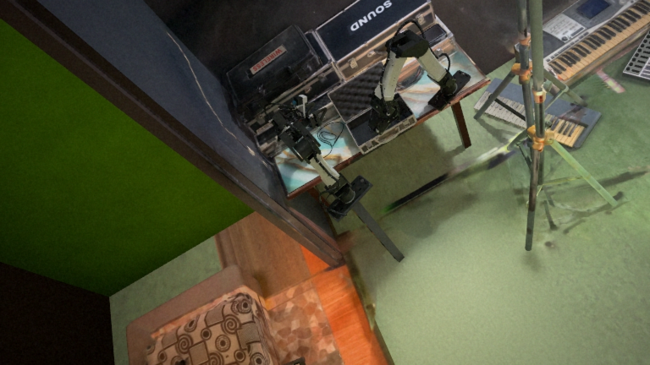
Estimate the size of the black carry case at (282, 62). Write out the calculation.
Real size: about 41.2 cm
Opposite edges: (232, 99), (310, 43)
Size in the image = sqrt((310 - 232)^2 + (99 - 43)^2) = 96 px
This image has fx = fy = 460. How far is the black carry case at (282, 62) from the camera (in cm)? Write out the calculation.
Distance from the camera = focal length * real size / size in the image = 460 * 41.2 / 96 = 197.4 cm
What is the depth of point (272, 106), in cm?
206.1
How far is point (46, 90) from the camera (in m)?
1.928
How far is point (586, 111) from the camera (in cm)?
245.8
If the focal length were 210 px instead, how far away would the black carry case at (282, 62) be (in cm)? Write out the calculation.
Distance from the camera = focal length * real size / size in the image = 210 * 41.2 / 96 = 90.1 cm
